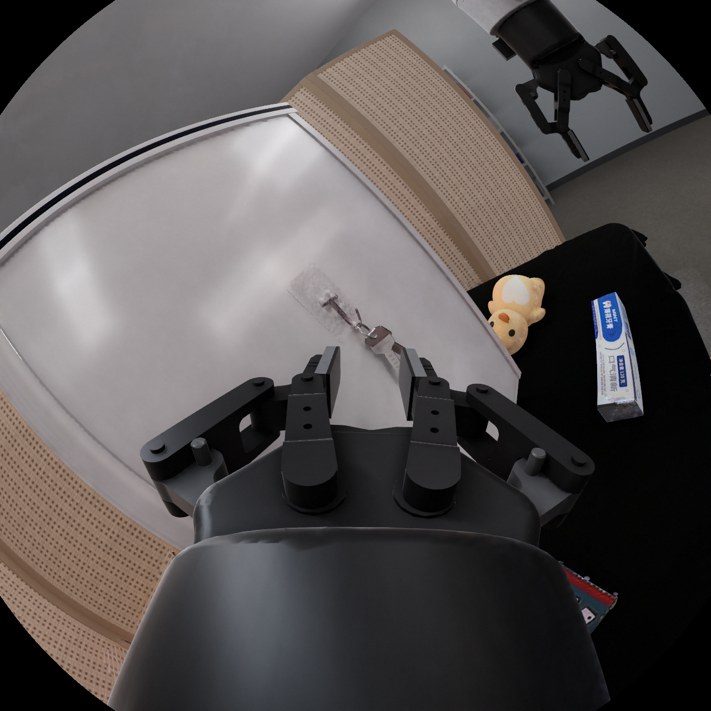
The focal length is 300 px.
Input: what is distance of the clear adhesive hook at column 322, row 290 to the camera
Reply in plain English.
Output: Roughly 226 mm.
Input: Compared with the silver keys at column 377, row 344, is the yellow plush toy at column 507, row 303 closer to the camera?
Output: no
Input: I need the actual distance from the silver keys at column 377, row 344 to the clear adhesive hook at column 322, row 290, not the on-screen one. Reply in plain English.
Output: Close to 61 mm.
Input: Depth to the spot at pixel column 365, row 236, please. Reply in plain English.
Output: I'd estimate 281 mm.
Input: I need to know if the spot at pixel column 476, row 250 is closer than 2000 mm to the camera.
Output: yes
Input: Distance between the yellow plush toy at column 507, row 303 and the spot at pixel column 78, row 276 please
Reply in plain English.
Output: My estimate is 653 mm.
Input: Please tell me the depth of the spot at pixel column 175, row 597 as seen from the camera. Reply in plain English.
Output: That's 20 mm.
